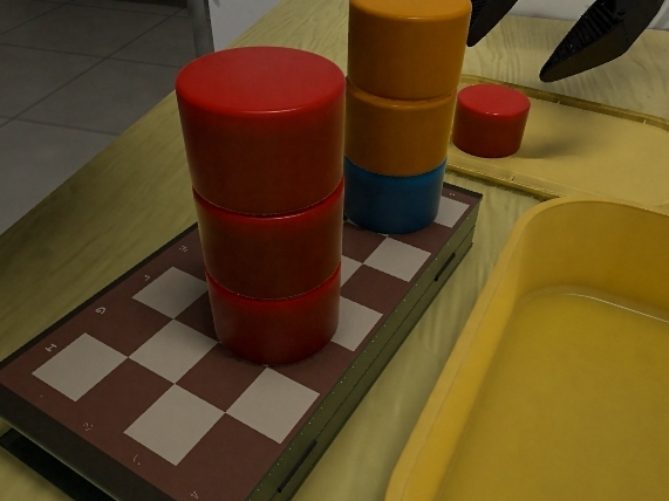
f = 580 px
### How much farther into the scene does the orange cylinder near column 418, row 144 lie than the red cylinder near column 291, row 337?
4.4 cm.

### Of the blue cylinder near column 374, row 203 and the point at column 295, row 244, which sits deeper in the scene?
The blue cylinder near column 374, row 203.

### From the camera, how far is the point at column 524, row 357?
28.8 cm.

